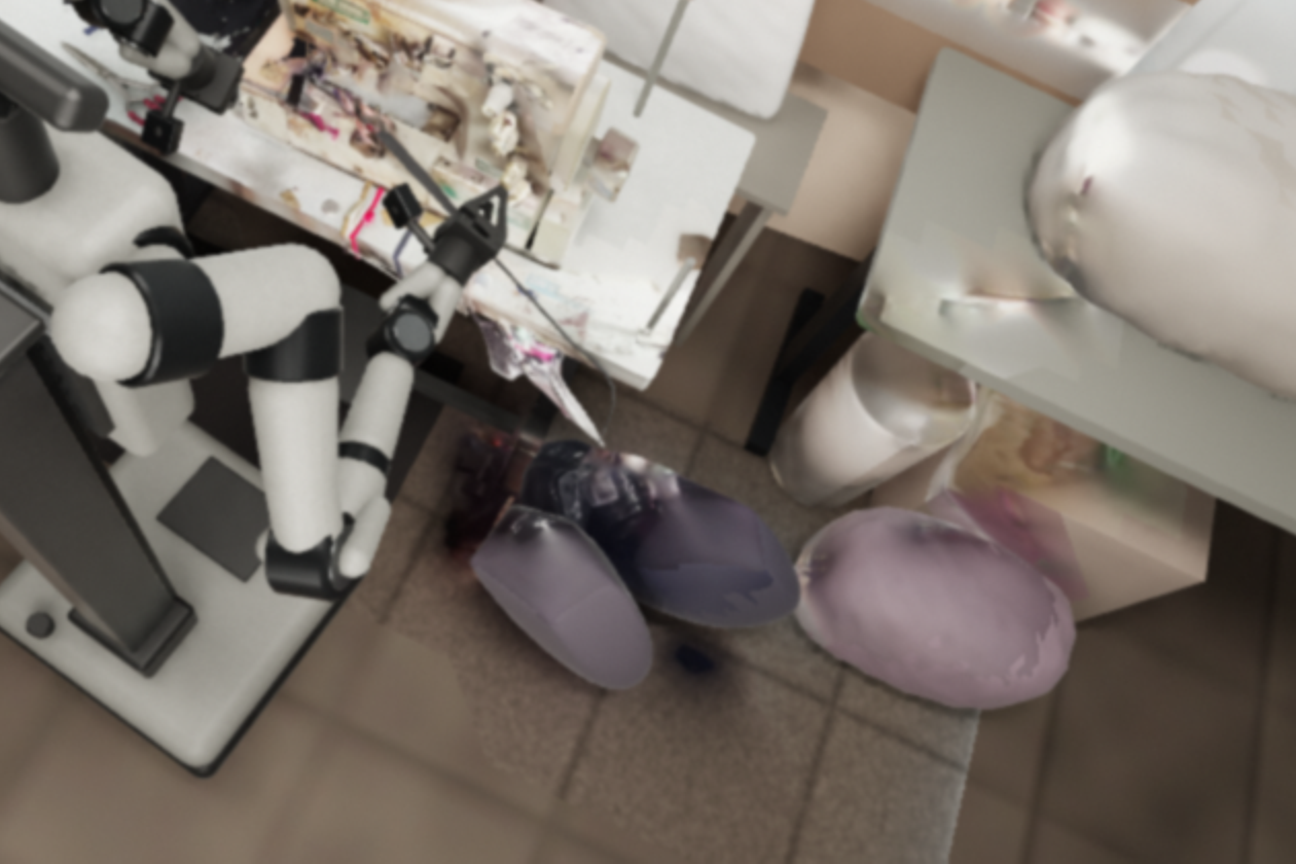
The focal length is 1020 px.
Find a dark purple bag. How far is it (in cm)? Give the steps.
Location: (712, 568)
Edge pixels: (522, 473), (798, 603)
Size in pixels = √((798 - 522)² + (603 - 473)²) = 305 px
Actual size ≈ 55.3 cm
Depth = focal length × actual size / size in pixels = 1020 × 55.3 / 305 = 184.9 cm
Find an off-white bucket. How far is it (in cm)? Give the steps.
Location: (862, 430)
Edge pixels: (819, 382), (912, 464)
Size in pixels = √((912 - 819)² + (464 - 382)²) = 124 px
Actual size ≈ 23.7 cm
Depth = focal length × actual size / size in pixels = 1020 × 23.7 / 124 = 195.0 cm
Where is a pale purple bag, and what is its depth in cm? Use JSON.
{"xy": [957, 609], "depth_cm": 180.7}
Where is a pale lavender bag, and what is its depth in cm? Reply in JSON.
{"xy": [556, 595], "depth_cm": 168.6}
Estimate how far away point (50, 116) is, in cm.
65.4
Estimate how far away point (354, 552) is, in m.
0.980
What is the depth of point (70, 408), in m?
0.987
